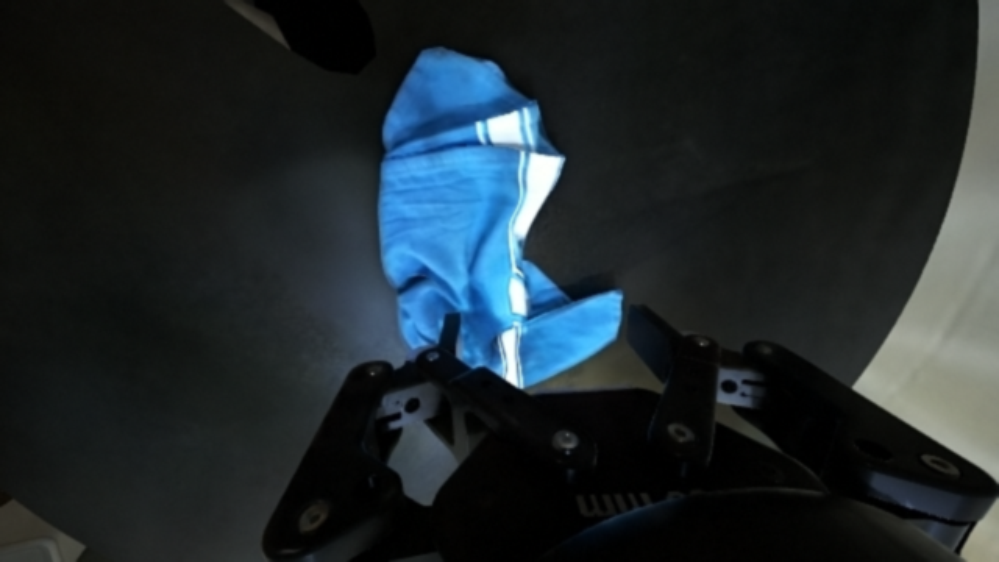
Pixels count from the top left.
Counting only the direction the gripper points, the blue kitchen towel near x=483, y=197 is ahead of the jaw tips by 0.096 m.
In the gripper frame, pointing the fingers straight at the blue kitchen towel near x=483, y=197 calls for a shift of 0.028 m left and 0.057 m up.
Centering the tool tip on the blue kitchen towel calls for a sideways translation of 0.028 m left.
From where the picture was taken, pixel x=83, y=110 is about 0.202 m away.
